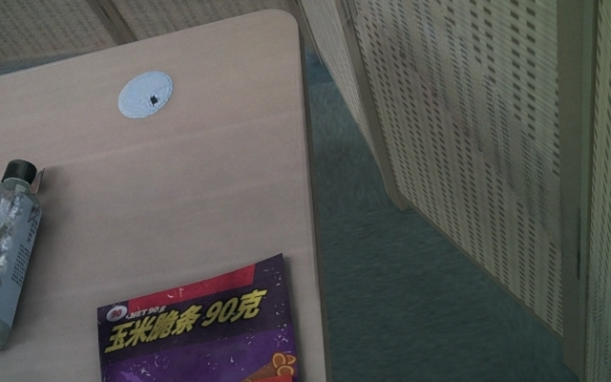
**Question:** If I'm looking through this camera, how far away is the light blue round disc at (158, 92)?
(A) 61 centimetres
(B) 39 centimetres
(C) 96 centimetres
**Answer:** C

**Question:** Please tell me the depth of the spot at pixel (576, 248) as seen from the camera.
(A) 100 centimetres
(B) 65 centimetres
**Answer:** A

**Question:** Work out how far the spot at pixel (219, 338) is from the camera's viewpoint.
(A) 136 centimetres
(B) 38 centimetres
(C) 72 centimetres
**Answer:** C

**Question:** Which is further into the scene, the spot at pixel (364, 93) or the spot at pixel (227, 91)?
(A) the spot at pixel (364, 93)
(B) the spot at pixel (227, 91)
**Answer:** A

